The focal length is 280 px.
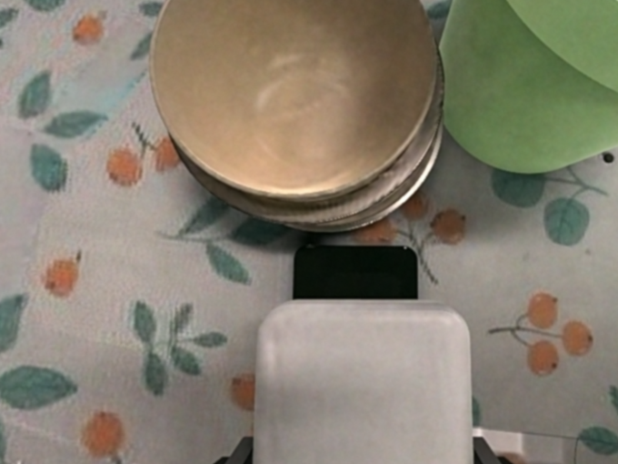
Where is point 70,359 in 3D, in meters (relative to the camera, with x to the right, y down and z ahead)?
(-0.133, 0.076, 0.199)

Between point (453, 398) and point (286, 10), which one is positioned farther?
point (286, 10)

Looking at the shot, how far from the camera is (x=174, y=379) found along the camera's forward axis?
18.4cm

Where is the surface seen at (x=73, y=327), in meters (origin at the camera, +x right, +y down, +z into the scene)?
(-0.133, 0.058, 0.201)

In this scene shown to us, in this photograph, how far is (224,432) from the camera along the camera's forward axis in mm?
174

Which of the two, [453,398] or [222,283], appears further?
[222,283]

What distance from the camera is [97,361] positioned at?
0.641 feet

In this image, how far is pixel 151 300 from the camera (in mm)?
192

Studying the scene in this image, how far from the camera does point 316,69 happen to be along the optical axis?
0.168m

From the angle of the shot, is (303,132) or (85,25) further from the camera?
(85,25)

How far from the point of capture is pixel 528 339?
140 millimetres

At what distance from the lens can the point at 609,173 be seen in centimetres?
13.6

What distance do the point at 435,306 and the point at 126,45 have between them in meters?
0.249

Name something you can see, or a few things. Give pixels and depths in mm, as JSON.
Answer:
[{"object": "beige bowl", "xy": [300, 60], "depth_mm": 169}]

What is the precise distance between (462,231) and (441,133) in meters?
0.060

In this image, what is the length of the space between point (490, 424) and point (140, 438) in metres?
0.205

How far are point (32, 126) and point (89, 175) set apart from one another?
0.050 meters

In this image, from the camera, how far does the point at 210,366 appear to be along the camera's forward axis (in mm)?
180
